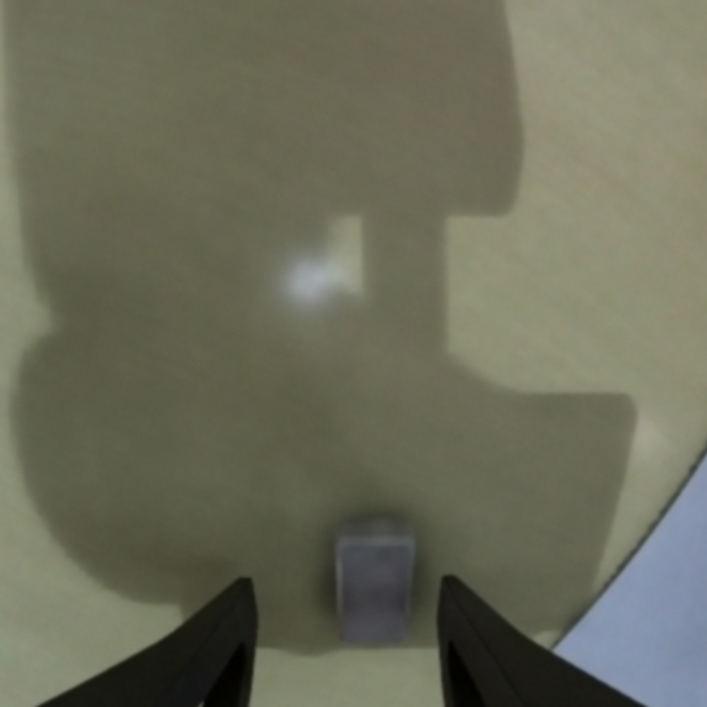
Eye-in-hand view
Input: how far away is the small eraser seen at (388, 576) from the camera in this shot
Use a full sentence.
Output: From the lens, the small eraser seen at (388, 576) is about 100 mm away.
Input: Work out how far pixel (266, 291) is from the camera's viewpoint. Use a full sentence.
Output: Relative to the camera, pixel (266, 291) sits at a depth of 95 mm.
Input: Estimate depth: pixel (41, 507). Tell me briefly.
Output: Along the camera's viewing axis, pixel (41, 507) is 108 mm out.
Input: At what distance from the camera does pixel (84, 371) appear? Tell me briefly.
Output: The depth at pixel (84, 371) is 98 mm.
